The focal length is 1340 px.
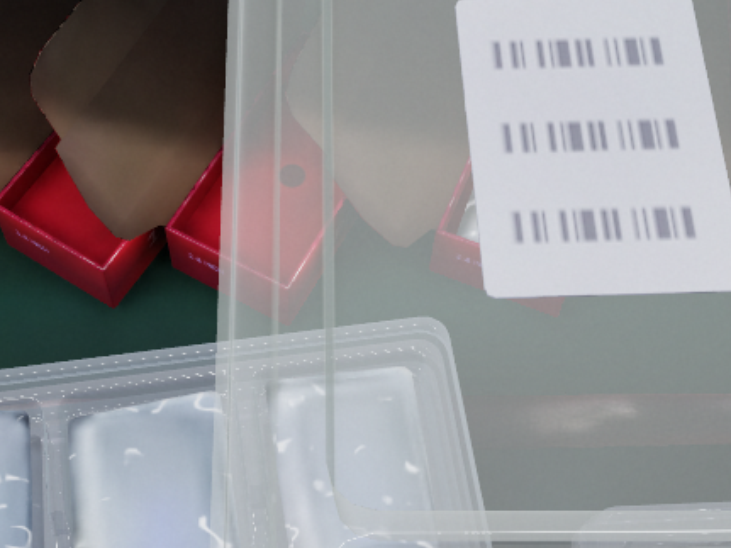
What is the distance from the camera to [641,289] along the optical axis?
0.187 m

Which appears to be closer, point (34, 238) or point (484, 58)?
point (484, 58)

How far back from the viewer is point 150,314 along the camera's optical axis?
67.5cm

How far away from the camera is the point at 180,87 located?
2.136ft

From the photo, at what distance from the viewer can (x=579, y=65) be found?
20.5 centimetres

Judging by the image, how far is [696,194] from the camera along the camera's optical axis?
19.5 centimetres

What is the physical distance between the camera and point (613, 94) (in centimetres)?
20.2

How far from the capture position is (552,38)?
20.7 centimetres

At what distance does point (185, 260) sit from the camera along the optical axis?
2.195ft

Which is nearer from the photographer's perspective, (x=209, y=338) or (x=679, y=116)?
(x=679, y=116)

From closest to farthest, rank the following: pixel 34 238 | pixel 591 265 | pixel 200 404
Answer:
pixel 591 265
pixel 200 404
pixel 34 238

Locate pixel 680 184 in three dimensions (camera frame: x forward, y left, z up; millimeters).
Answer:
(196, -46, 13)

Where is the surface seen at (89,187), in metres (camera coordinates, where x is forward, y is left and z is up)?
(0.617, 0.129, 0.040)

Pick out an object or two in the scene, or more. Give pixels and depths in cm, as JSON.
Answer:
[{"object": "small white card", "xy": [579, 106], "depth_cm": 20.1}]

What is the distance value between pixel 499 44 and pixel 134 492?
0.364 m

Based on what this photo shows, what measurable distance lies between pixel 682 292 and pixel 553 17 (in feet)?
0.162

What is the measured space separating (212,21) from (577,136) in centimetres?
48.8

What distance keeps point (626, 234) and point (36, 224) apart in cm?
51.6
